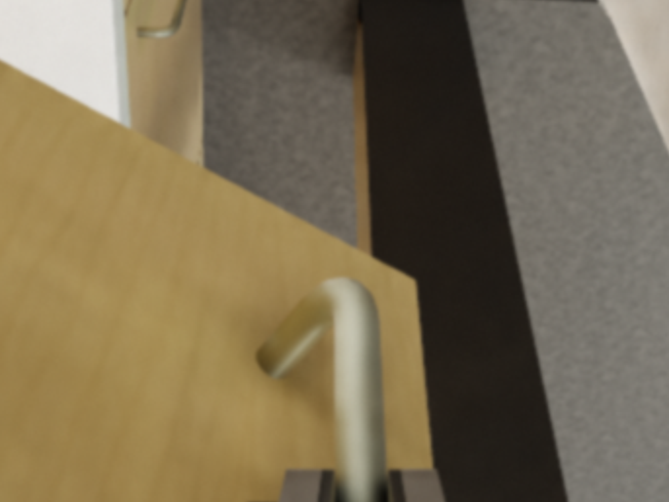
measured depth of point (492, 446): 86.4 centimetres.
point (174, 59) observed depth: 111.6 centimetres.
distance camera to point (207, 206): 23.2 centimetres.
sensor-to-point (190, 65) distance: 127.6 centimetres.
point (642, 14) z-depth: 29.2 centimetres.
more distant of point (519, 139) / point (53, 83): Point (519, 139).
